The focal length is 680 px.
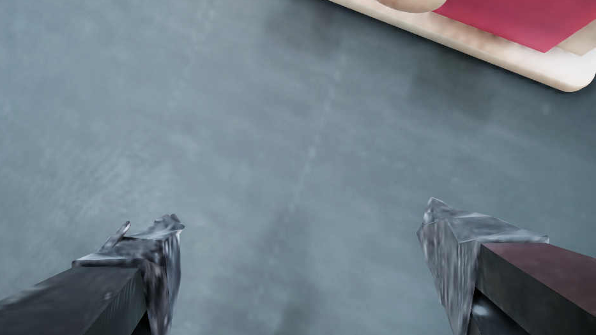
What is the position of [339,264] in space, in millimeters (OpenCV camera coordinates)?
(13, 31, 214)

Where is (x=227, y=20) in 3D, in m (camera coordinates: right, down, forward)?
(-0.023, -0.048, 0.222)

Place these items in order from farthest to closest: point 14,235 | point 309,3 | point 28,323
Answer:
point 309,3, point 14,235, point 28,323

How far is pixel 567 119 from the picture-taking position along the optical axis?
0.23 m

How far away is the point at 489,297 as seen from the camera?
119mm

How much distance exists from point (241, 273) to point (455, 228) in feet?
0.31

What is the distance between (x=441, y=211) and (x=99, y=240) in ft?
0.37

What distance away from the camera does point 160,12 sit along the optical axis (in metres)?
0.22

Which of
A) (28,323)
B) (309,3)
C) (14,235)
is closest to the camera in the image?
(28,323)

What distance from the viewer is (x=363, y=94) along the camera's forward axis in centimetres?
22.3

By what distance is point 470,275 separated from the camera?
124 mm

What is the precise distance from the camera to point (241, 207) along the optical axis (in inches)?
8.39

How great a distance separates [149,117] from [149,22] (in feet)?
0.10

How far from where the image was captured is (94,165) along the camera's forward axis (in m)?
0.21

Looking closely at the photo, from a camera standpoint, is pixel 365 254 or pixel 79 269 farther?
pixel 365 254

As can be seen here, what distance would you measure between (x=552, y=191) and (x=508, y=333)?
0.11 metres

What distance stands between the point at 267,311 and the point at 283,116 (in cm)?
6.2

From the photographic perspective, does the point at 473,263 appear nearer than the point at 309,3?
Yes

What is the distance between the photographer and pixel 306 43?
22.4 cm

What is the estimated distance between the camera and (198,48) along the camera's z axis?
0.720 feet

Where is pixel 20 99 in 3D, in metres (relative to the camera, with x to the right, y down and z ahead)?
(-0.087, -0.021, 0.211)

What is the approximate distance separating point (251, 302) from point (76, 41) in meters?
0.10
